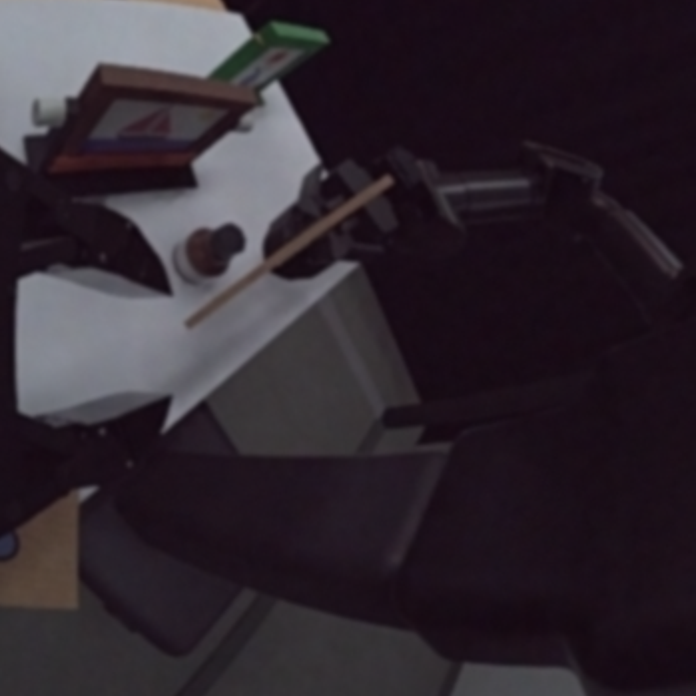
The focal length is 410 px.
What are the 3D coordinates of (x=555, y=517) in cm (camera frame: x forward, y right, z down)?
(25.5, 15.2, 12.8)

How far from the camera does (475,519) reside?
11.83 inches

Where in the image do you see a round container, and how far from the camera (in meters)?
(196, 244), 0.352 meters

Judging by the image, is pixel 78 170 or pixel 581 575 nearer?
pixel 581 575

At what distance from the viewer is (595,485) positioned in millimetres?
245

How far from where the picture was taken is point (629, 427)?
0.838 feet

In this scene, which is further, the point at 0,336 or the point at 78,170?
the point at 78,170

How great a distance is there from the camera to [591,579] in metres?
0.187

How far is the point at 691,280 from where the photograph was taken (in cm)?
36.5

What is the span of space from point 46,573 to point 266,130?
59.4 centimetres

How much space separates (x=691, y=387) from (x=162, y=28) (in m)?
0.703

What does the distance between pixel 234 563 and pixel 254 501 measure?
0.085 m

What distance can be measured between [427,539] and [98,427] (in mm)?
278

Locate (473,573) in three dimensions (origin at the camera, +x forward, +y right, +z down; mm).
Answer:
(254, 92, 164)

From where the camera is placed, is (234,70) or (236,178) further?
(236,178)

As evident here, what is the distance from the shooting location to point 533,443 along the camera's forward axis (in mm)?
338

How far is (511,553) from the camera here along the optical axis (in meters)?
0.251

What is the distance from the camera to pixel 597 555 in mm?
197
